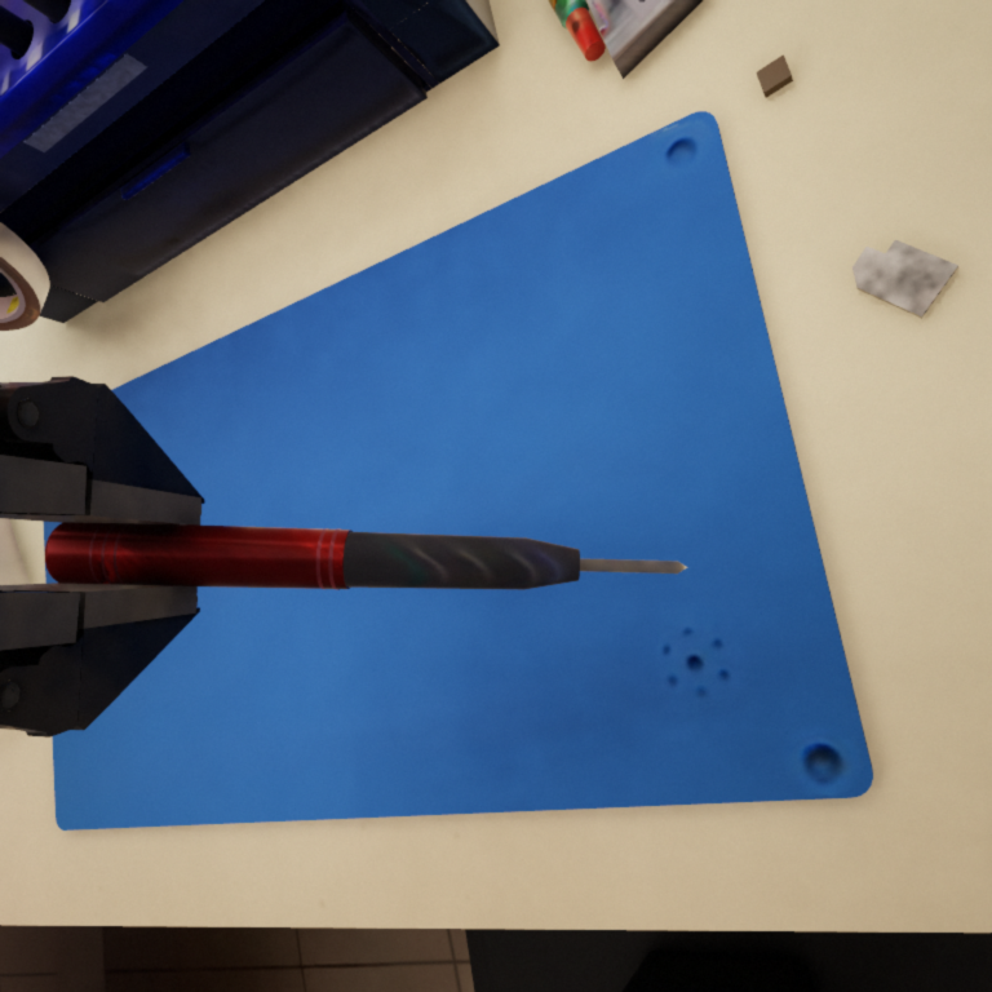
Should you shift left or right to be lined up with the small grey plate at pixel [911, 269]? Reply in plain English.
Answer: I'm going with right.
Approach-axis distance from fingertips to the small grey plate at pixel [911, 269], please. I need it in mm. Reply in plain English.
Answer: Estimated 38 millimeters.
